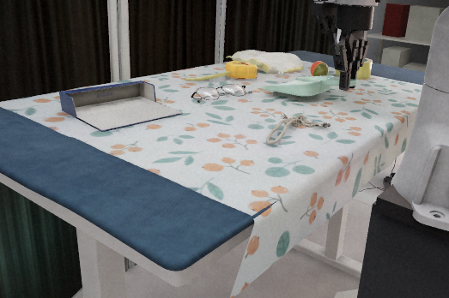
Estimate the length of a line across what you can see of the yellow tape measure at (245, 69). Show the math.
Physical size ≈ 8.0 cm
Opposite edges: (225, 69), (257, 69)
Apparent size = 257 − 225 = 32 px
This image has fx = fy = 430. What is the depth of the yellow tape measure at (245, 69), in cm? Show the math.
Depth = focal length × physical size / apparent size = 430 × 8.0 / 32 = 107.5 cm
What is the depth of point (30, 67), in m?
0.97
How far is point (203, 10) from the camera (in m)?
1.54
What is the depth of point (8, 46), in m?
0.90
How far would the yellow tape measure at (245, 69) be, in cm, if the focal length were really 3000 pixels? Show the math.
Depth = focal length × physical size / apparent size = 3000 × 8.0 / 32 = 750.0 cm
